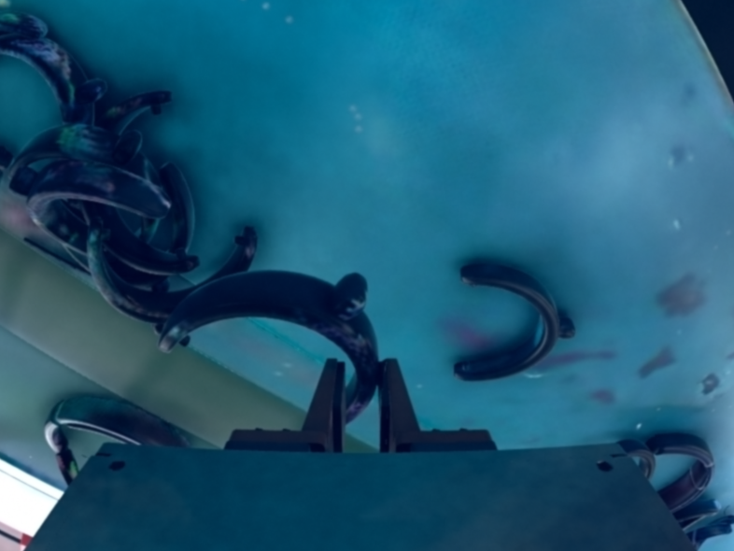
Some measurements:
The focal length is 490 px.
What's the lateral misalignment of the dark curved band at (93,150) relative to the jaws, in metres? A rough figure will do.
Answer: Left 0.12 m
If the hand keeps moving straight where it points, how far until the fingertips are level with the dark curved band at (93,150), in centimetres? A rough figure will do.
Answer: Approx. 3 cm
